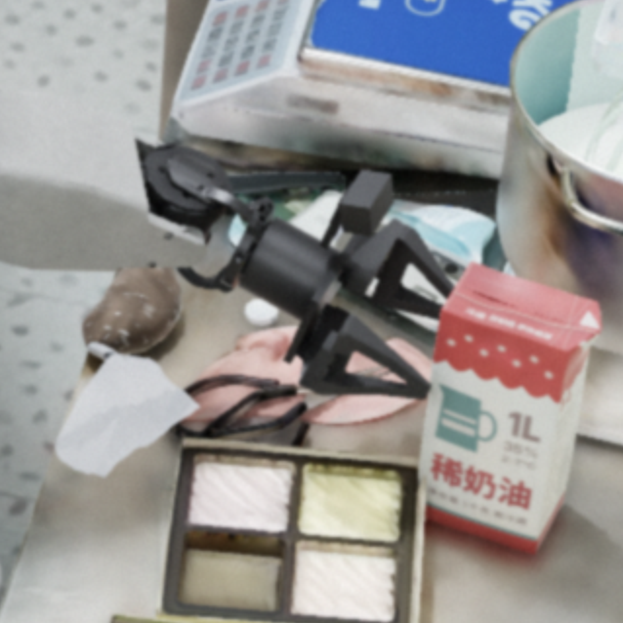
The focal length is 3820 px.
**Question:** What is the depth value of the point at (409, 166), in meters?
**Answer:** 3.02 metres

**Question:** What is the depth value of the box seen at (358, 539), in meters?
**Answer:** 2.67 metres

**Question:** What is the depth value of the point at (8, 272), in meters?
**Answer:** 4.11 metres

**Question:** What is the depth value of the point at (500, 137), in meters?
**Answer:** 2.97 metres

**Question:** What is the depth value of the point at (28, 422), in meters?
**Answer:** 3.94 metres

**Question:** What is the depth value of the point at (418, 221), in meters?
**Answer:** 2.98 metres

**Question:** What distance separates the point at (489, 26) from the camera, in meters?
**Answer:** 3.00 metres

